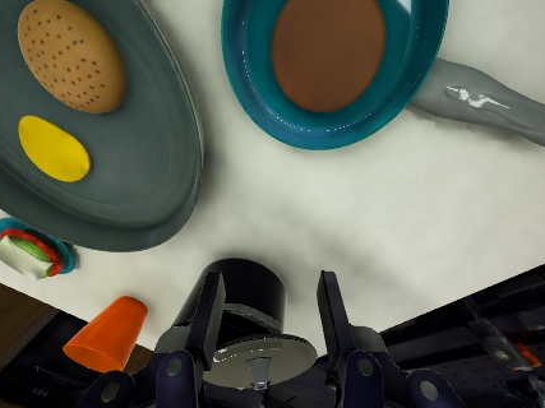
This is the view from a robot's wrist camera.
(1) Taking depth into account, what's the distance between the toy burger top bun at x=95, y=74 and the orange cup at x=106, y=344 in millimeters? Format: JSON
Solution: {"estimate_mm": 308}
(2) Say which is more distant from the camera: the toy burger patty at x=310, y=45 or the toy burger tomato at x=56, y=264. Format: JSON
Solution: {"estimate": "toy burger tomato"}
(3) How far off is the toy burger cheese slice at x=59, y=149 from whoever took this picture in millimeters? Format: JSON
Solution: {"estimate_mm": 204}
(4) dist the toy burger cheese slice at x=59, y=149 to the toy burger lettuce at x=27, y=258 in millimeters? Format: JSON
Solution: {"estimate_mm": 172}
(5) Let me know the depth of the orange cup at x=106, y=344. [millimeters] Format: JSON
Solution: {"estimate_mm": 284}
